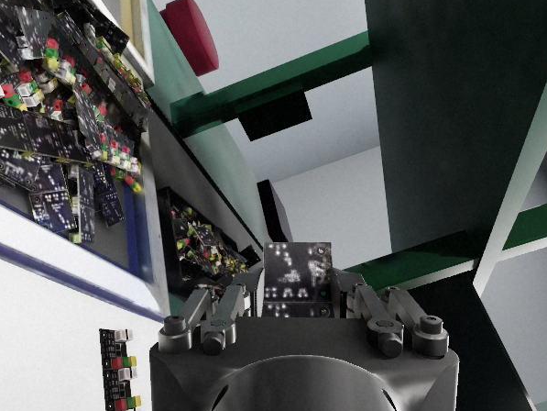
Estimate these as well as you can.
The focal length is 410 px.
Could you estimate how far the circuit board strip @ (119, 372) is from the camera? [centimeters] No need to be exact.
37 cm
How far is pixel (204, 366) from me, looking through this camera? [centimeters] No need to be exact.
12 cm
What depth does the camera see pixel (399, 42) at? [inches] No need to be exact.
22 in
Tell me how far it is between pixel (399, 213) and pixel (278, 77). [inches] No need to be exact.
20 in
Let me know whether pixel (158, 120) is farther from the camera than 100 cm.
no
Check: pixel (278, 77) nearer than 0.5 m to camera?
no
